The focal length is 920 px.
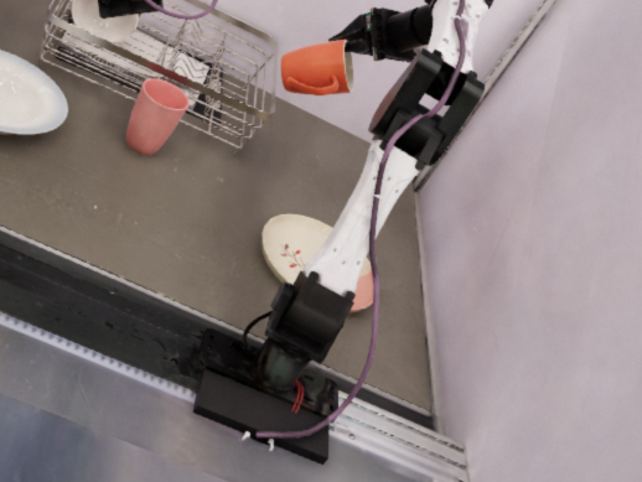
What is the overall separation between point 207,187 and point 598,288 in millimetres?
632

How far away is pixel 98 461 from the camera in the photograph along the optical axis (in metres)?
0.991

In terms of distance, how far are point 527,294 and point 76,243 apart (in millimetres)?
646

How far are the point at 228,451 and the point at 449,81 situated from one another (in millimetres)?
525

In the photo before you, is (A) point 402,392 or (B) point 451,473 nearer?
(B) point 451,473

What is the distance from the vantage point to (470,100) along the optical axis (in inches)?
44.00

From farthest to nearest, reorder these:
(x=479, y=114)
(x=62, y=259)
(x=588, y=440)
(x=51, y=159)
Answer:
(x=479, y=114), (x=51, y=159), (x=62, y=259), (x=588, y=440)

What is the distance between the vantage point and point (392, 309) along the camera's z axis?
1499 mm

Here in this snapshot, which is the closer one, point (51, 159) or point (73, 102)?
point (51, 159)

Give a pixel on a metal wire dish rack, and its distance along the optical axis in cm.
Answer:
(144,62), 145.7 cm

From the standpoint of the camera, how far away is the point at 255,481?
108.4 cm

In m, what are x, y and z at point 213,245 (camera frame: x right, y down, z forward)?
(-0.162, 0.007, 1.382)

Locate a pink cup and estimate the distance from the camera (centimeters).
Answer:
(159, 108), 139.5 centimeters

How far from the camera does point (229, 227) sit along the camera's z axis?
1.438 metres

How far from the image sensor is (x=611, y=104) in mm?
1354

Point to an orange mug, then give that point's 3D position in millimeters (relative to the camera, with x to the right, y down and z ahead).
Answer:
(315, 62), at (-9, -275, 1405)

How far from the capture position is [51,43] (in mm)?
1512

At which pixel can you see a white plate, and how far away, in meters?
[29, 94], 1.390 meters

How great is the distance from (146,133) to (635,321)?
768mm

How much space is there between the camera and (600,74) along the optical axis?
56.03 inches

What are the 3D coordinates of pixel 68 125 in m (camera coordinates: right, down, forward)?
(-0.395, -0.181, 1.420)
